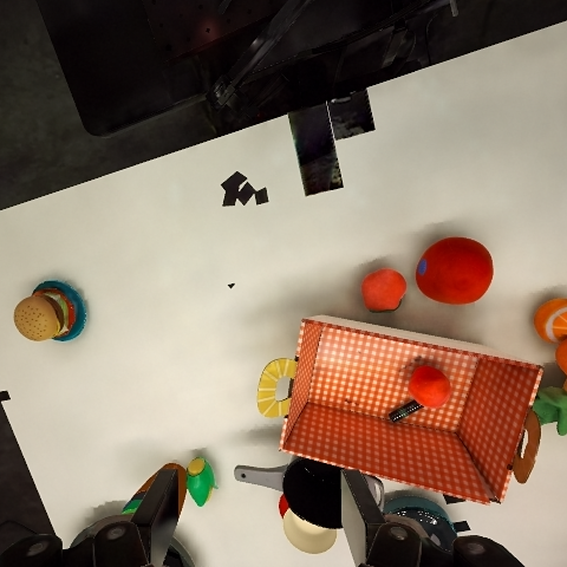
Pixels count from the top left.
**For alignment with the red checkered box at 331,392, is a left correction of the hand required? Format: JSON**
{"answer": false}

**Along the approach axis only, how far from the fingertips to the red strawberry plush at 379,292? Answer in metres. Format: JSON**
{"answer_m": 0.320}

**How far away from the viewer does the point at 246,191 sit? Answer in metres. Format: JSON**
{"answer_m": 0.525}

